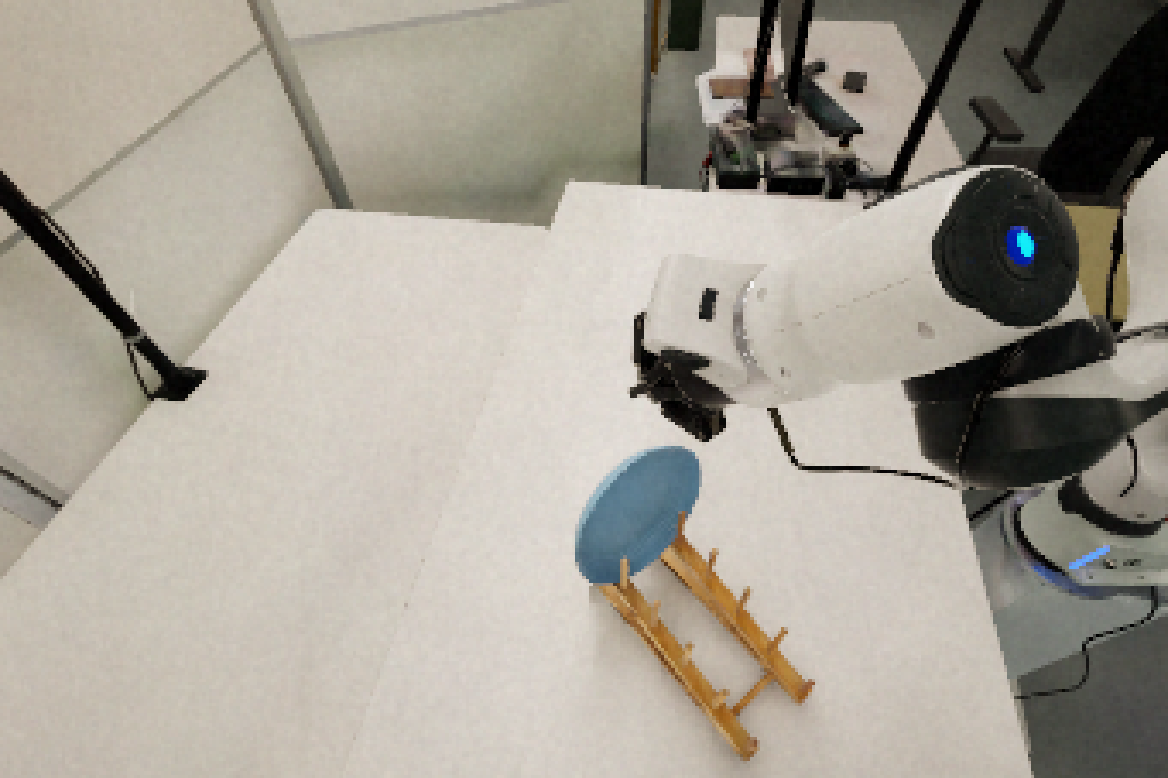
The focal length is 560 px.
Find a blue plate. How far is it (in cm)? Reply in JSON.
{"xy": [645, 526], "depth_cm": 73.0}
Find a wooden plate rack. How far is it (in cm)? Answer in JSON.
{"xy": [731, 608], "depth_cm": 72.0}
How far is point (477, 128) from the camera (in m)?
1.62
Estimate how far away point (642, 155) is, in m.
1.92
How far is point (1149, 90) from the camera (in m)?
1.48
